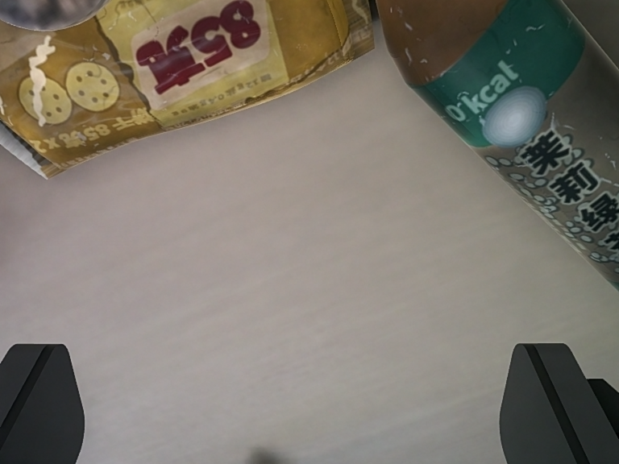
Pixel column 97, row 312 — depth?
14.8 in
Pixel column 132, row 343 — depth?
15.2 in
Pixel column 17, row 116 — depth?
11.1 in
Pixel column 522, row 206 — depth?
13.4 in
Pixel column 209, row 437 — depth?
16.8 in
Pixel column 493, row 118 — depth?
9.8 in
